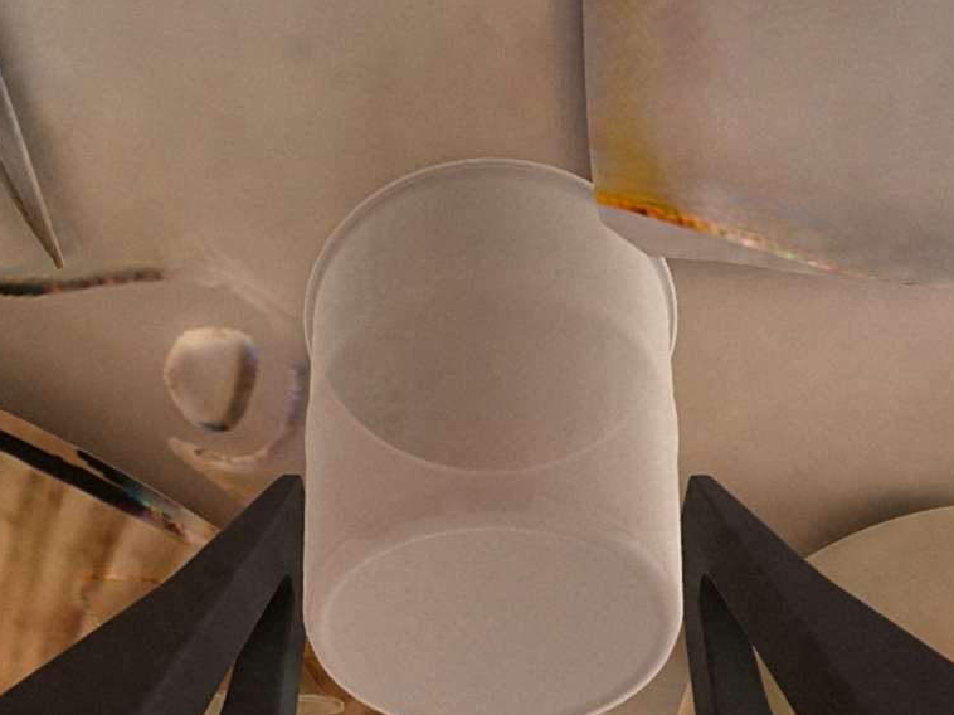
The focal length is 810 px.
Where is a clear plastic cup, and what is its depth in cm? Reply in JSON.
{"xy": [419, 473], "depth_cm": 9.1}
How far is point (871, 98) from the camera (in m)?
0.096
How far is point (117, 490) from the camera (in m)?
0.160
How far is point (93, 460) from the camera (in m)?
0.160
